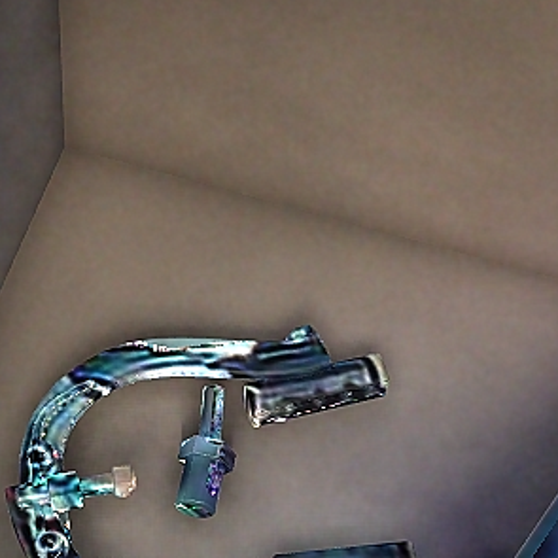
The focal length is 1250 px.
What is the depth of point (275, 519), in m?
0.397
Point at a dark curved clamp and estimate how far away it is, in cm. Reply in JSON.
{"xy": [303, 377], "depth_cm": 41.2}
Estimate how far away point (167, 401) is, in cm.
41.7
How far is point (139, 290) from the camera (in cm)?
44.2
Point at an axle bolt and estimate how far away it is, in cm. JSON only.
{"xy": [203, 487], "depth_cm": 38.5}
